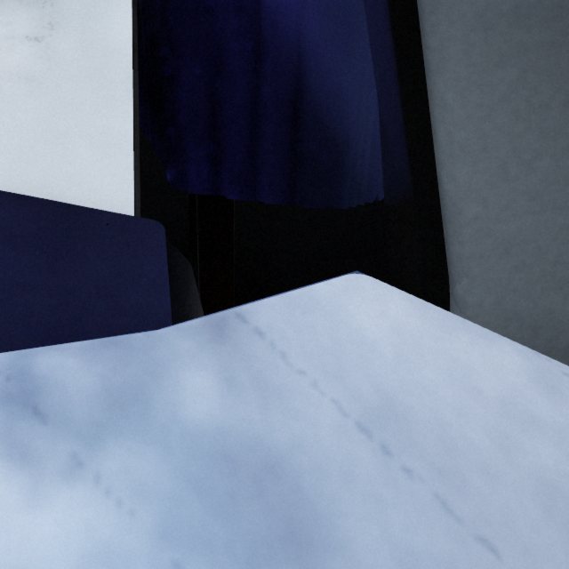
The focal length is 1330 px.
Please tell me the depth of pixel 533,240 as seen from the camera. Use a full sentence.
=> Looking through the camera, pixel 533,240 is about 58.1 cm away.
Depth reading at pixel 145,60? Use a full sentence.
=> The depth at pixel 145,60 is 97.2 cm.
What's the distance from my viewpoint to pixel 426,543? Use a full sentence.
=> Relative to the camera, pixel 426,543 sits at a depth of 28.8 cm.
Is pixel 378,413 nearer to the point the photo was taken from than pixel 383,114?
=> Yes
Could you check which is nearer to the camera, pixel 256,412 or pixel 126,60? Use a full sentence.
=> Of the two, pixel 256,412 and pixel 126,60, the one nearest the camera is pixel 256,412.
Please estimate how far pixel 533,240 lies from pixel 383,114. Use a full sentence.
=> The straight-line distance between pixel 533,240 and pixel 383,114 is 15.3 cm.
